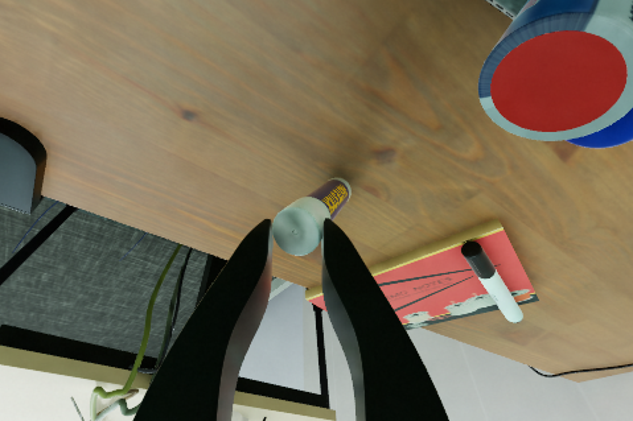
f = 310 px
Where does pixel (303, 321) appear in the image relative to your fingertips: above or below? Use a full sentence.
In the image, pixel (303, 321) is below the fingertips.
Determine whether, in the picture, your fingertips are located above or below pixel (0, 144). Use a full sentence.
The fingertips appear below pixel (0, 144) in the picture.
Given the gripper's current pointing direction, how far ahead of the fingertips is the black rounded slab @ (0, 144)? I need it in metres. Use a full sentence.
The fingertips would draw level with the black rounded slab @ (0, 144) after a forward move of 0.052 m.
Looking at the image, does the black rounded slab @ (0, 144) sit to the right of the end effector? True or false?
false
